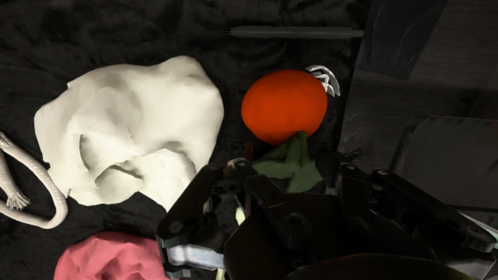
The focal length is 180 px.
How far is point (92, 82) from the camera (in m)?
0.156
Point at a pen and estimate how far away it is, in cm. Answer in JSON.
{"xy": [303, 35], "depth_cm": 17.6}
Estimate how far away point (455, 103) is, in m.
1.089
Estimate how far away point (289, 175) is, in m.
0.209
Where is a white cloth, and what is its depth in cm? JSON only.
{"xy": [165, 120], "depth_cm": 16.5}
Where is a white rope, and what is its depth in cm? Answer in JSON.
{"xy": [23, 155], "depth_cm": 23.0}
